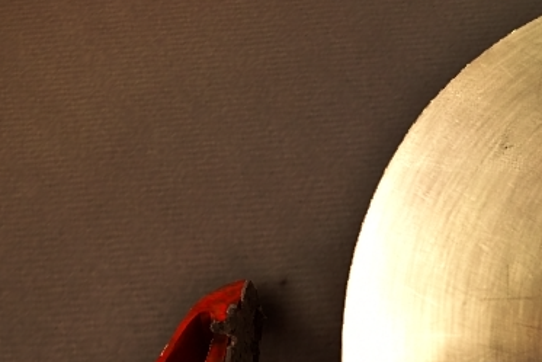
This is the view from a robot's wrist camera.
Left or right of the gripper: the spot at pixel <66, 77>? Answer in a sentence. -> To line up with the spot at pixel <66, 77>, the gripper must shift left.
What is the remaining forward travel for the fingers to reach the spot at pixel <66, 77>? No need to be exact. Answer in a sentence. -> Depth-wise, along the approach, the spot at pixel <66, 77> lies in front of the fingers by 4 cm.
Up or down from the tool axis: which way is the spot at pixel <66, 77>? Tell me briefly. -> It's up in the gripper's frame.
